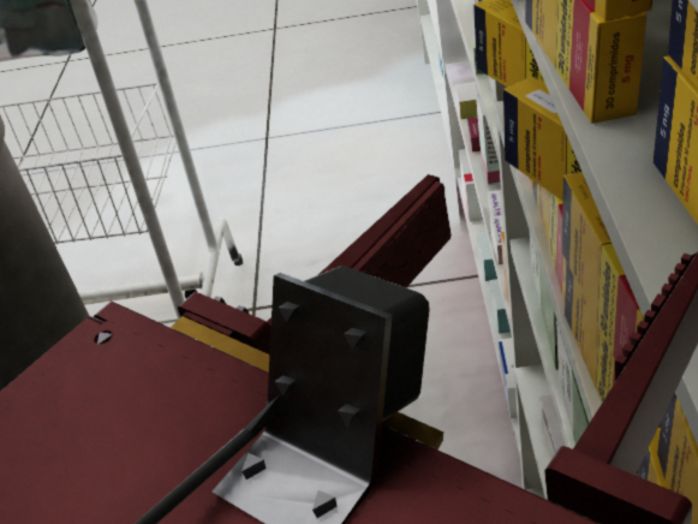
### which is deeper point <676, 21> or point <495, 25>
point <495, 25>

### Along the viewing direction, how far away is point <562, 257>?
559 mm

### what depth is point <159, 315> at
1598 mm

### Measured from the camera, is point <183, 356> farther than point <256, 423>? Answer yes or no.
yes

### From this vantage point, how far off is point <3, 361>?
622 mm

### Give an estimate of the distance between point <676, 21> and point <495, 25>.
300 mm

### In the actual world, point <3, 361> is how far from point <256, 423>?
479 mm

